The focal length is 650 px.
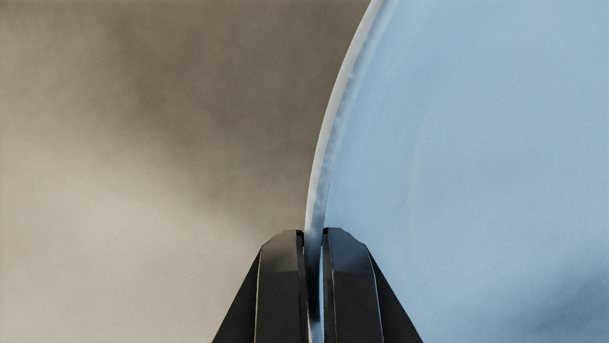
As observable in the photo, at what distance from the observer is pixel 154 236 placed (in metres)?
0.21

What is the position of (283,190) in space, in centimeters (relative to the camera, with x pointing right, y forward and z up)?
(-0.7, 22.7, -0.7)

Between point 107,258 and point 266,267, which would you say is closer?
point 266,267

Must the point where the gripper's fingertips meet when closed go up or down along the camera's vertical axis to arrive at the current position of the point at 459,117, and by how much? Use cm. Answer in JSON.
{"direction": "up", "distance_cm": 2.7}

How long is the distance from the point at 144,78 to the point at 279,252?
0.10m

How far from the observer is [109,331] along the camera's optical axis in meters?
0.21

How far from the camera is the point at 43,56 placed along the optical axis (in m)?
0.18

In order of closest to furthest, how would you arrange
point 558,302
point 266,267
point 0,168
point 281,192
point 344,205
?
1. point 266,267
2. point 344,205
3. point 0,168
4. point 558,302
5. point 281,192

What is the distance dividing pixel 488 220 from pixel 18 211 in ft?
0.43

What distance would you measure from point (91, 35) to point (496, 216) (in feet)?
0.41

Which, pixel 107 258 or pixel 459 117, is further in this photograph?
pixel 107 258

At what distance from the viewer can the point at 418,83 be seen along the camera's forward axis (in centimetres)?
14.6

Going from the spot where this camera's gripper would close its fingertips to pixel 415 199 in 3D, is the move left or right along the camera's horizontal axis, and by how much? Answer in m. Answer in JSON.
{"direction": "right", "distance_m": 0.025}

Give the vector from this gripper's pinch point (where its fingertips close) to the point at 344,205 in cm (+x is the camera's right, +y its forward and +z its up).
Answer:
(0.7, 1.2, 0.7)

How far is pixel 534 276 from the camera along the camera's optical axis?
19.4 centimetres

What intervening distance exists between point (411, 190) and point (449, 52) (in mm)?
34

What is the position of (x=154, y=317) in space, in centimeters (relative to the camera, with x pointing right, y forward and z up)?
(-4.9, 21.3, -4.8)

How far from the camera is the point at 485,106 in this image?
158mm

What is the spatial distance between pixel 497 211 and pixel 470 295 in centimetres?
2.6

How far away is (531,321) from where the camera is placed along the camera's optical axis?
0.20 meters

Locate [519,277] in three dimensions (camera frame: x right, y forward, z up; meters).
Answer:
(0.063, 0.191, -0.031)

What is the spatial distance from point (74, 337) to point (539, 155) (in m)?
0.15

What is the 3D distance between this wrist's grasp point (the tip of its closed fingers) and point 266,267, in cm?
3.0

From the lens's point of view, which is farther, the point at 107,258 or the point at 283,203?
the point at 283,203

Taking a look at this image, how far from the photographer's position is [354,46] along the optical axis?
4.47 inches

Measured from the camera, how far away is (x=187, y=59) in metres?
0.20

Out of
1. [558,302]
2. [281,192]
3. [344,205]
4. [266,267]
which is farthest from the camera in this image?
[281,192]
